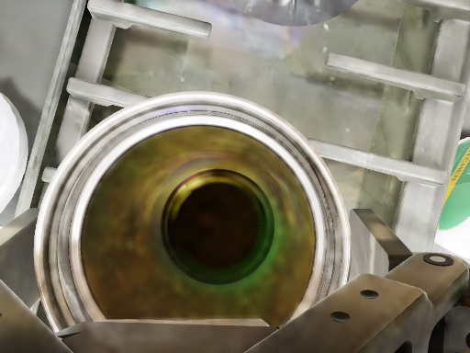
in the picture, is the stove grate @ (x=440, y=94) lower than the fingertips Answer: No
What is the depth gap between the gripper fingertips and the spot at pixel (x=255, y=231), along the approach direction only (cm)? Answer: 13.1 centimetres
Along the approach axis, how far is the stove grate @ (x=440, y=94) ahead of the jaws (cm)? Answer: 17.4 centimetres
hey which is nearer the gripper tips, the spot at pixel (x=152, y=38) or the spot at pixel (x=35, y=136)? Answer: The spot at pixel (x=35, y=136)
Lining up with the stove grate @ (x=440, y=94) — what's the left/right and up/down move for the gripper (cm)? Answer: Right: 14.2 centimetres, up: 2.9 centimetres
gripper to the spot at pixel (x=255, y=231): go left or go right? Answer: Right
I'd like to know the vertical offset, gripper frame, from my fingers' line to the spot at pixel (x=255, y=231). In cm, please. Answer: Down: 4.9 centimetres
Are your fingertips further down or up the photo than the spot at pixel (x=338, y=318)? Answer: Up
